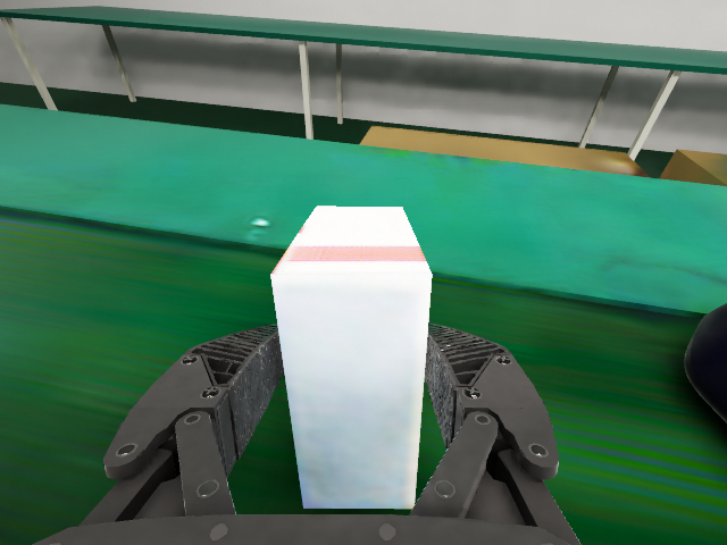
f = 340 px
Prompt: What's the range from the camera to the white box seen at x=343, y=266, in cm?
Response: approx. 13.7 centimetres

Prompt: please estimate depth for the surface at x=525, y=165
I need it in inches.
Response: approx. 25.3 inches

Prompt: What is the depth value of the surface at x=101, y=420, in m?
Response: approx. 0.262 metres

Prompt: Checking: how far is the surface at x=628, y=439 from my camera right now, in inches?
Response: approx. 10.0 inches

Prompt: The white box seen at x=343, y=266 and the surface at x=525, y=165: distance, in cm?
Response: approx. 63.0 centimetres

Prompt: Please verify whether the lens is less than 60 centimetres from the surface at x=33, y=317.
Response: yes

